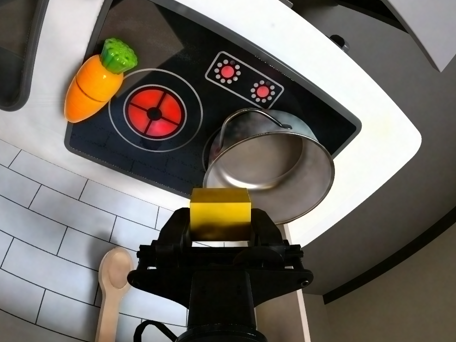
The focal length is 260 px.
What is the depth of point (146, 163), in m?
0.28
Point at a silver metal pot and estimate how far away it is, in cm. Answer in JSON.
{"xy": [276, 181], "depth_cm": 29.5}
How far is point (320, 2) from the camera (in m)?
0.61
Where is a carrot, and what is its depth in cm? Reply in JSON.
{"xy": [110, 66], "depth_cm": 17.3}
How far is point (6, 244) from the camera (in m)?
0.19
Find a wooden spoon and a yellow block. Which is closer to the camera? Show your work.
Wooden spoon: pixel (107, 274), depth ≈ 21.0 cm
Yellow block: pixel (215, 210), depth ≈ 16.4 cm
Comparison: 16.4 < 21.0
Answer: yellow block
